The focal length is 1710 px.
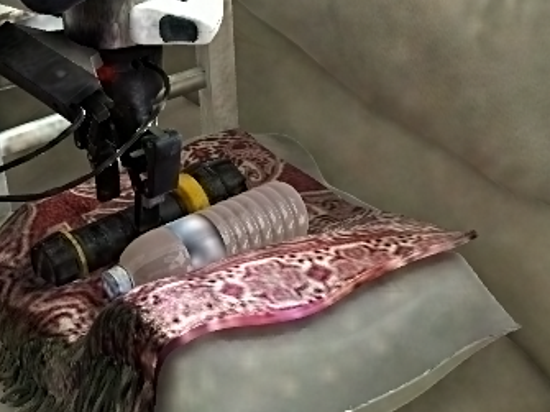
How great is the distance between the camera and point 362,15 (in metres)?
1.60

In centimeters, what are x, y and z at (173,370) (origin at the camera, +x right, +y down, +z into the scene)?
(-7.5, 12.1, 126.1)

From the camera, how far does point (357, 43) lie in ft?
5.32

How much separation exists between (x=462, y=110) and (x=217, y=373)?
0.37 metres

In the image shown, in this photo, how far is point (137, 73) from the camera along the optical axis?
141.3 cm

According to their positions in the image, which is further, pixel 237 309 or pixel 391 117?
pixel 391 117

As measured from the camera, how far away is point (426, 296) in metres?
1.37

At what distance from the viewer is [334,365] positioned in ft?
4.34

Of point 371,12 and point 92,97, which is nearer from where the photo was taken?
point 92,97

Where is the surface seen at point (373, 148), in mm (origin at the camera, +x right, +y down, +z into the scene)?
(95, -56, 1654)

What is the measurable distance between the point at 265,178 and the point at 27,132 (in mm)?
241

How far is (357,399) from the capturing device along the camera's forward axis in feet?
4.38

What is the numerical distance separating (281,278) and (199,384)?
12.2 cm

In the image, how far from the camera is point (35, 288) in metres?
1.48

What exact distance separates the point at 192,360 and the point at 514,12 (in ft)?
1.33

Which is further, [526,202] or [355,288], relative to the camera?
[526,202]

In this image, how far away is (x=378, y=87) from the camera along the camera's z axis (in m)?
1.61
